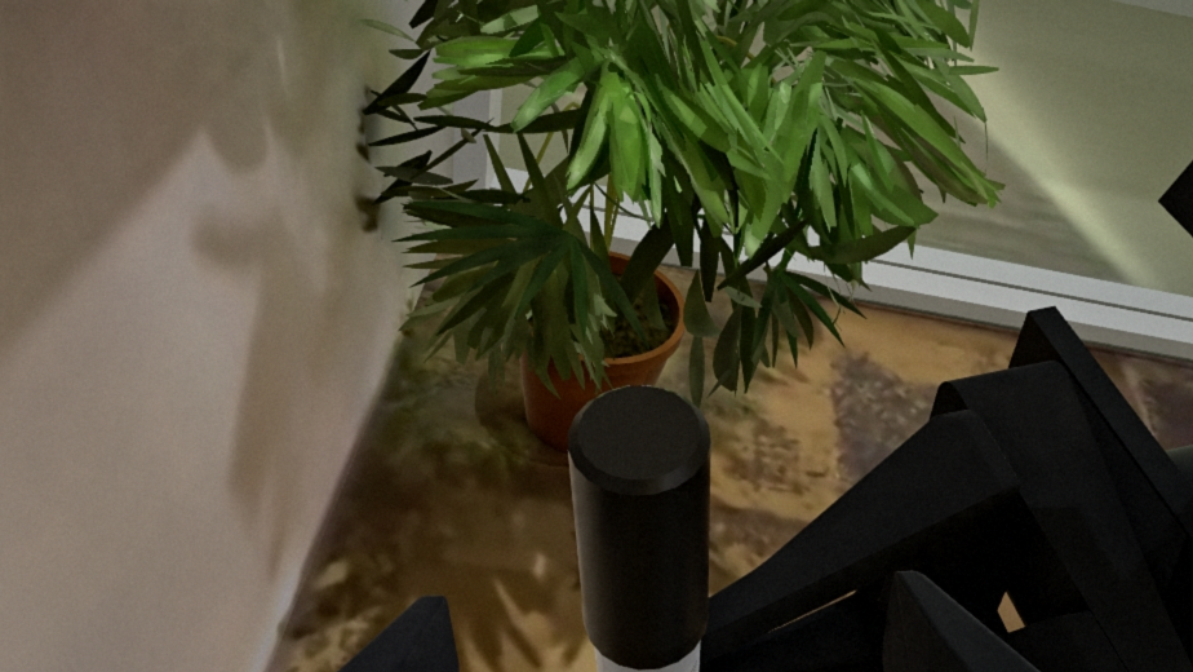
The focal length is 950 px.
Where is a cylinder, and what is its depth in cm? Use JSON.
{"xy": [639, 459], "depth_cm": 10.2}
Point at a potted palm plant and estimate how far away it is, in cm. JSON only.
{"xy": [562, 348], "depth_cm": 77.3}
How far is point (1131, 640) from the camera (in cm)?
14.2
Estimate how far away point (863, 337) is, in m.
1.461
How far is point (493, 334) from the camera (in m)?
0.732
